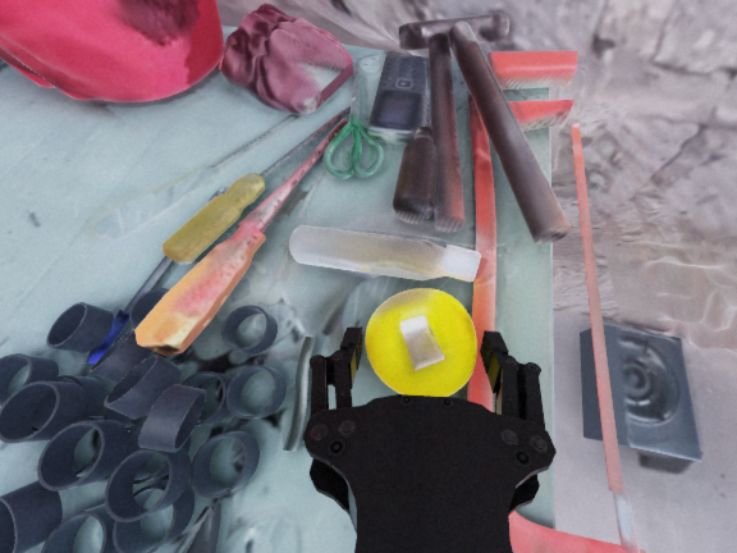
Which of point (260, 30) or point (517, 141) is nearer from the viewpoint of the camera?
point (517, 141)

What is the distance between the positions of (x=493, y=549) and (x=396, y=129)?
280 millimetres

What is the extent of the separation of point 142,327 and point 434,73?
0.989ft

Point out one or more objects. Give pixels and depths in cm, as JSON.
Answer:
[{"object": "yellow tape measure", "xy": [402, 355], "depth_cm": 16.1}, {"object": "maroon rag", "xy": [268, 68], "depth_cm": 28.9}, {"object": "red hacksaw", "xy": [538, 539], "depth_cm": 13.6}, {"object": "dark grey ring", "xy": [131, 402], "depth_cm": 16.0}]

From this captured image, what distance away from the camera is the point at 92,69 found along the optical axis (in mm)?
279

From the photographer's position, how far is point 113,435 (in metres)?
0.171

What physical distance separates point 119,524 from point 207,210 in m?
0.186

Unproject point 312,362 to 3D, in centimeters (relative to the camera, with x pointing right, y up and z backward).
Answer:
(-2.4, -4.1, -14.4)

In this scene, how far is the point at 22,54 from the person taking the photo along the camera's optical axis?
0.283 metres

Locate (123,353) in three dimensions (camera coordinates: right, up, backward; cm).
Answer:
(-13.6, -4.4, -18.7)

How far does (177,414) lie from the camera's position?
0.152 m

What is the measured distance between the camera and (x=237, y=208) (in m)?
0.240

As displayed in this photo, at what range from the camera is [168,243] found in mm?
222

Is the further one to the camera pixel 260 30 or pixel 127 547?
pixel 260 30

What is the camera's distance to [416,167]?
0.215 metres

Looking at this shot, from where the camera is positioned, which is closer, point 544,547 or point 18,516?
point 544,547

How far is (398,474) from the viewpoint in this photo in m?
0.092

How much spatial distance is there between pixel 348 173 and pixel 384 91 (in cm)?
10.4
